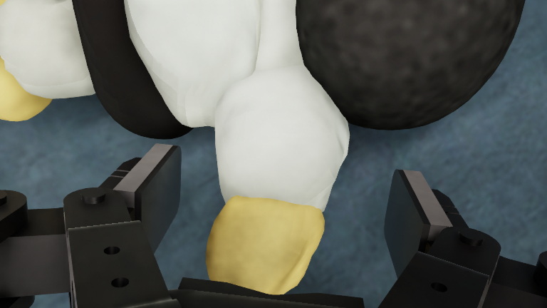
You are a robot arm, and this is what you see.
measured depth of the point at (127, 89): 0.138 meters
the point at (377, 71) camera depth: 0.124 meters
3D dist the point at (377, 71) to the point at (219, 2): 0.043 meters
